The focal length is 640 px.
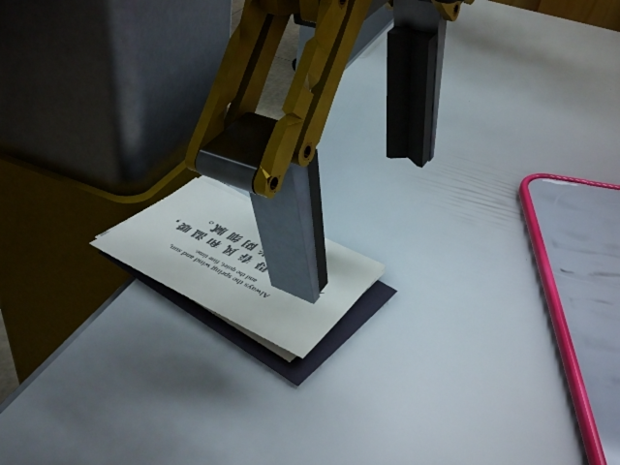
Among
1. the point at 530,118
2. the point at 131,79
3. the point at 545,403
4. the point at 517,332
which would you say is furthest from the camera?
the point at 530,118

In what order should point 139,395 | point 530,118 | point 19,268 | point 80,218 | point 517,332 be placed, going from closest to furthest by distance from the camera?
point 139,395, point 517,332, point 80,218, point 19,268, point 530,118

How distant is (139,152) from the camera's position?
421 mm

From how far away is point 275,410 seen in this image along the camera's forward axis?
0.298m

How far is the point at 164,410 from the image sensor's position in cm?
29.1

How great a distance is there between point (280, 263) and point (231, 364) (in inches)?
3.44

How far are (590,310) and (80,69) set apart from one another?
33.1 centimetres

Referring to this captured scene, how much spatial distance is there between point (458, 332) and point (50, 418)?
8.21 inches

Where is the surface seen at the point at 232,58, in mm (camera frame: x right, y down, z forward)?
(-24, -54, 201)

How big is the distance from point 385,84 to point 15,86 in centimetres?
31.8

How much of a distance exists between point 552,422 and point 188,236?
22.0 centimetres

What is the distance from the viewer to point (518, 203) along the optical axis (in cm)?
46.1

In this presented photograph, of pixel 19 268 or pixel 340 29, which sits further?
pixel 19 268

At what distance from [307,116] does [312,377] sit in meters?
0.157

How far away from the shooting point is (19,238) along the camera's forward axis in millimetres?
491

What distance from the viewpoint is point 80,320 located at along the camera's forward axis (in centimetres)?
51.8

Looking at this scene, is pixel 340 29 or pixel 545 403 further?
pixel 545 403

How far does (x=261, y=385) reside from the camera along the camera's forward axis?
0.308 meters

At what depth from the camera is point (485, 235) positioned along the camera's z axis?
1.395 feet

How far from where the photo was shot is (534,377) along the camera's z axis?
0.332m

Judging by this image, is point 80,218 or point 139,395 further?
point 80,218

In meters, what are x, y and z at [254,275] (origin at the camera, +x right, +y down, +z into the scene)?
(-0.031, 0.024, 0.357)

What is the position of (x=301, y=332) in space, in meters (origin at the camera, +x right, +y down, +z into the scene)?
(-0.004, 0.051, 0.324)
